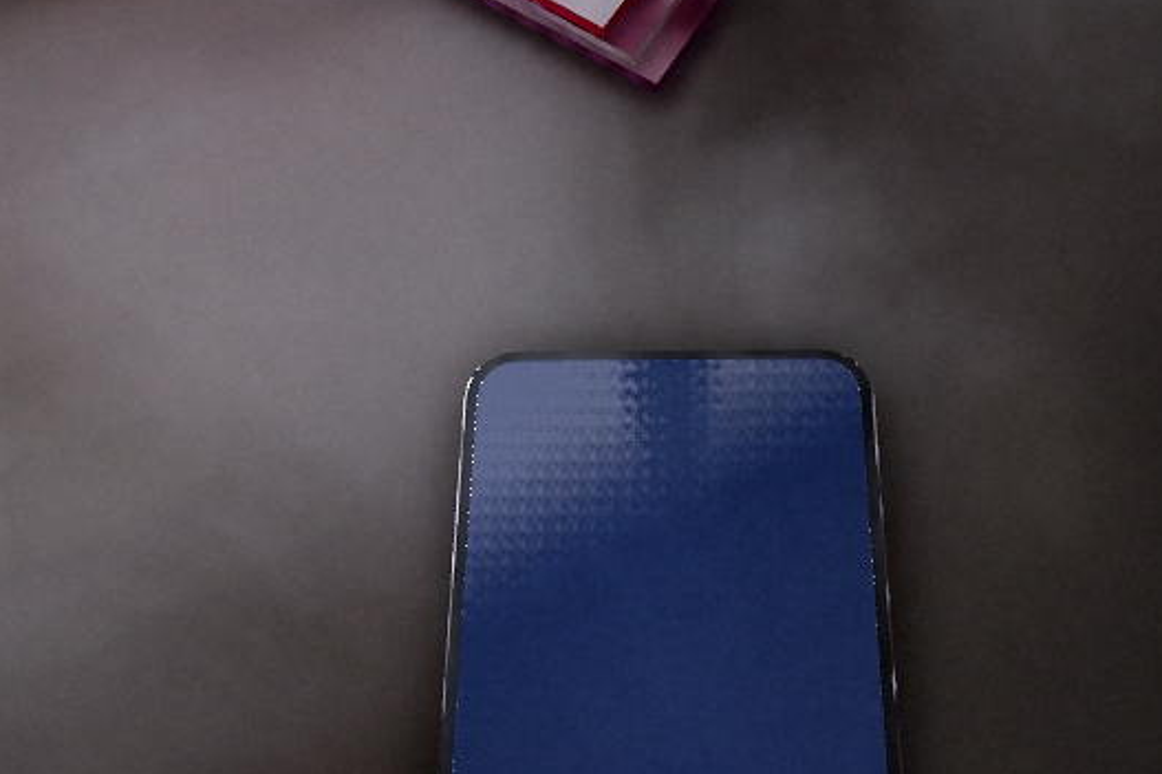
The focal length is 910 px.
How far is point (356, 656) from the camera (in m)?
0.158
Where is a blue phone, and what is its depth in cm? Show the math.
Location: (620, 719)
Endpoints: (443, 697), (897, 697)
Size in pixels = 897 - 443 = 454 px
Actual size ≈ 7.4 cm
Distance = focal length × actual size / size in pixels = 910 × 7.4 / 454 = 14.8 cm
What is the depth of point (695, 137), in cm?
19.1
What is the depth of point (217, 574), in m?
0.162
